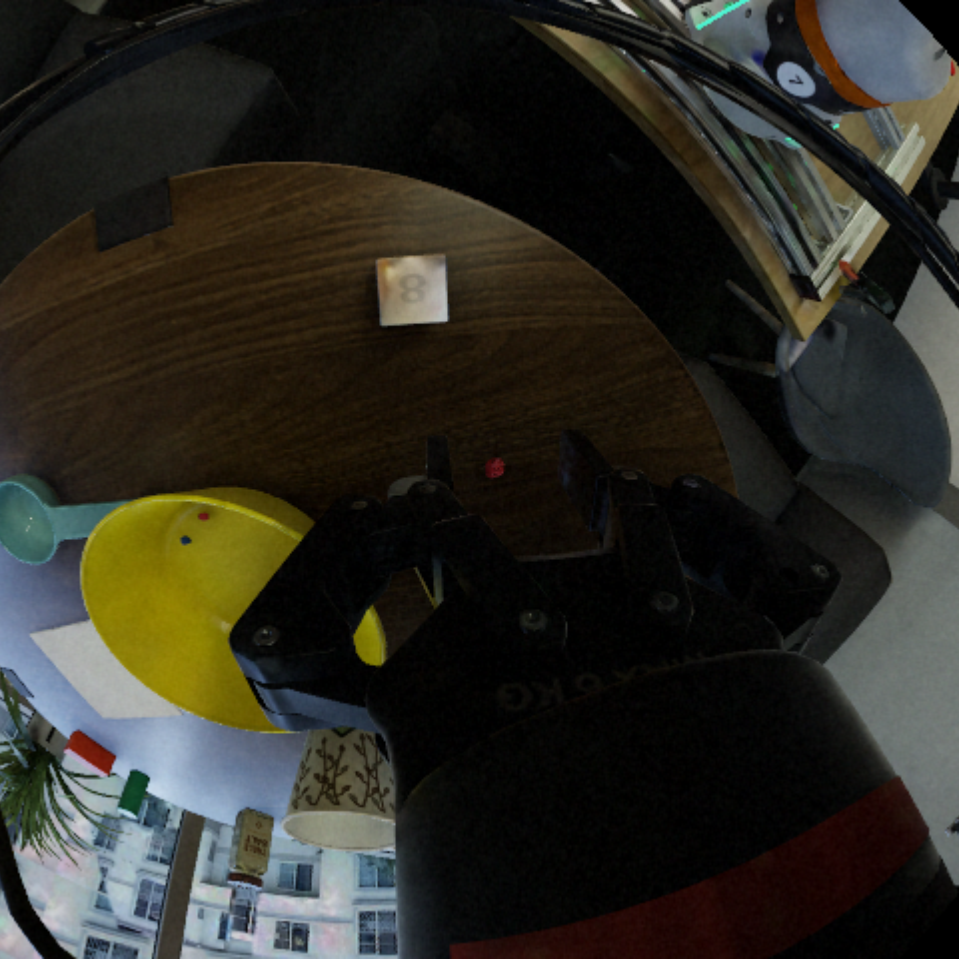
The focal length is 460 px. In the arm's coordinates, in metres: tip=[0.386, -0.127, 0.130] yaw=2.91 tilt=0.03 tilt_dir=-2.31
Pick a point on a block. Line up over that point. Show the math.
Block: pixel (416, 288)
Spot straight below the gripper: (477, 400)
Offset right in the picture ≈ -0.029 m
Offset up in the picture ≈ 0.060 m
Picture right, in the arm's axes = (cos(yaw), sin(yaw)) = (cos(2.91), sin(2.91)) = (-0.973, 0.230)
Picture up, in the arm's axes = (-sin(yaw), cos(yaw)) = (-0.230, -0.973)
Move = offset right × picture right + offset up × picture up = -0.029 × (-0.973, 0.230) + 0.060 × (-0.230, -0.973) = (0.014, -0.065) m
New position = tip + move = (0.386, -0.127) + (0.014, -0.065) = (0.400, -0.192) m
Length of the move = √(0.014² + (-0.065)²) = 0.066 m
Lined up before the move (within 0.02 m)? 0.066 ≥ 0.02, so no
